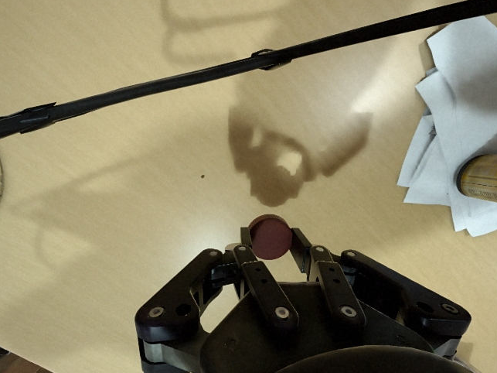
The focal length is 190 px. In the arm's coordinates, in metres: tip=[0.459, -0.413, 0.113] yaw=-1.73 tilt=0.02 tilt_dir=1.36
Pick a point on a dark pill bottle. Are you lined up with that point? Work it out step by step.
Dark pill bottle: at (488, 181)
Where the gripper would land: (262, 217)
Offset right in the image ≈ 0.206 m
Offset up in the image ≈ 0.056 m
Image right, in the arm's axes = (cos(yaw), sin(yaw)) = (cos(-1.73), sin(-1.73)) = (-0.159, -0.987)
Image up, in the arm's axes = (-sin(yaw), cos(yaw)) = (0.987, -0.159)
Move = offset right × image right + offset up × image up = 0.206 × (-0.159, -0.987) + 0.056 × (0.987, -0.159) = (0.023, -0.212) m
New position = tip + move = (0.459, -0.413) + (0.023, -0.212) = (0.482, -0.625) m
Distance to move = √(0.023² + (-0.212)²) = 0.213 m
Lined up (within 0.02 m)? 0.213 ≥ 0.02, so no
